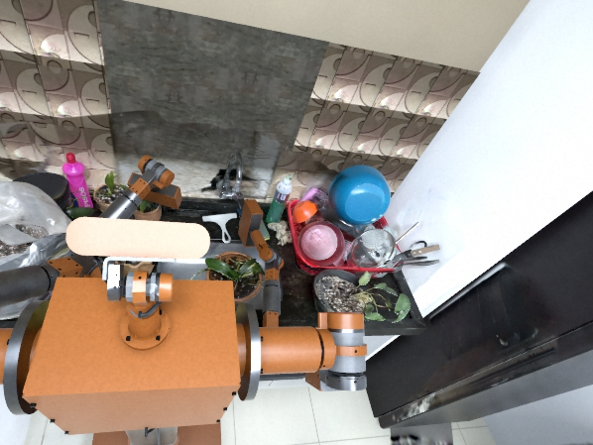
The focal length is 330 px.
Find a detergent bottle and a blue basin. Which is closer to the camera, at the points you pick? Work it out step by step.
Detergent bottle: at (276, 212), depth: about 139.6 cm
Blue basin: at (348, 192), depth: about 117.8 cm
Compare the depths: 117.8 < 139.6
Closer: blue basin
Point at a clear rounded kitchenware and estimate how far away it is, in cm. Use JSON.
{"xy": [379, 246], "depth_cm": 128.3}
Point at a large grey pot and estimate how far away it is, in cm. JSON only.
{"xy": [328, 288], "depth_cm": 121.9}
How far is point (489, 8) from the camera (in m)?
0.958
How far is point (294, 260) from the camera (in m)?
1.366
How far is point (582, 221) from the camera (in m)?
1.018
